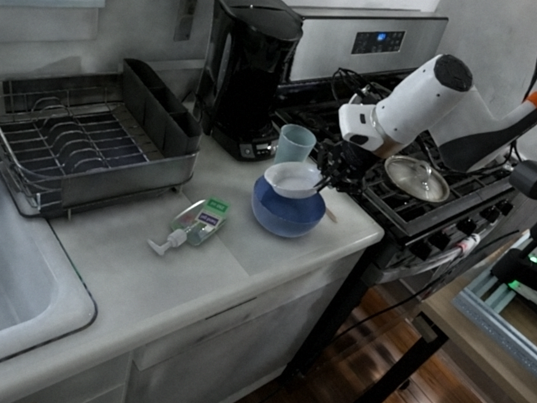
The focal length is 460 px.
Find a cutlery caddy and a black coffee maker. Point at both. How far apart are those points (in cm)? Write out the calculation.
Cutlery caddy: at (162, 113), depth ≈ 96.6 cm
Black coffee maker: at (229, 69), depth ≈ 107.9 cm
Gap in the image plane ≈ 19.1 cm
Depth gap = 107.9 - 96.6 = 11.3 cm
Distance = sqrt(gap in the image plane^2 + depth gap^2) = sqrt(19.1^2 + 11.3^2) = 22.2 cm
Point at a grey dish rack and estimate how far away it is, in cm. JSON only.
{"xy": [162, 176], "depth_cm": 94.2}
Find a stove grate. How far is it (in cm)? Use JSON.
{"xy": [412, 228], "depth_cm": 114.3}
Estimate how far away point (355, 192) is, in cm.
90.9
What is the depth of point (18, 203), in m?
0.85
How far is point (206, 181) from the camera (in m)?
1.08
